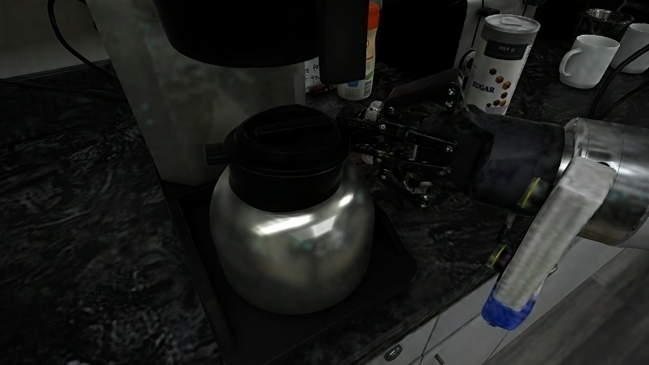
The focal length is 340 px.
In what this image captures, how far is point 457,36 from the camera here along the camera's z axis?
672 mm

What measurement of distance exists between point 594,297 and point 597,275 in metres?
0.122

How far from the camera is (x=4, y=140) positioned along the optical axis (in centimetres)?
58.0

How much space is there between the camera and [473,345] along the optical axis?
0.737 m

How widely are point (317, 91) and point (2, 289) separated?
1.875 feet

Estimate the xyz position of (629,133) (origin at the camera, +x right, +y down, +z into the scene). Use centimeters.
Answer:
(20.7, -3.3, 23.3)

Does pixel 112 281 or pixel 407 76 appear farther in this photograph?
pixel 407 76

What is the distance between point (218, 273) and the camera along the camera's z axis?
1.232 ft

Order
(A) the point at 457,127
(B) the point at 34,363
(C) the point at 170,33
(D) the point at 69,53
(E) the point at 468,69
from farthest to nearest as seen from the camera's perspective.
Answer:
1. (E) the point at 468,69
2. (D) the point at 69,53
3. (B) the point at 34,363
4. (A) the point at 457,127
5. (C) the point at 170,33

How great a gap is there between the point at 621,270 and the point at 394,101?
5.570ft

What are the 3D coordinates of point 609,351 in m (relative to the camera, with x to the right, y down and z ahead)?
(0.978, 0.580, 1.178)

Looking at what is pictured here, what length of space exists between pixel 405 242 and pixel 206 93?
0.293 m

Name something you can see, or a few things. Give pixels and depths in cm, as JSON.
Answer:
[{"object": "silver coffee pot", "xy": [327, 223], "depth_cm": 28.6}, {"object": "white mug", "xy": [595, 57], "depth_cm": 69.3}, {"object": "cone filter", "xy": [608, 16], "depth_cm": 88.2}]

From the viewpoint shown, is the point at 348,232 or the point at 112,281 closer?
the point at 348,232

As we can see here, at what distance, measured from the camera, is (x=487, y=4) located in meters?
0.662

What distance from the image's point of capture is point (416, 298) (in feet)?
1.219

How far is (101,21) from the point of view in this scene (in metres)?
0.314

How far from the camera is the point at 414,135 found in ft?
0.922
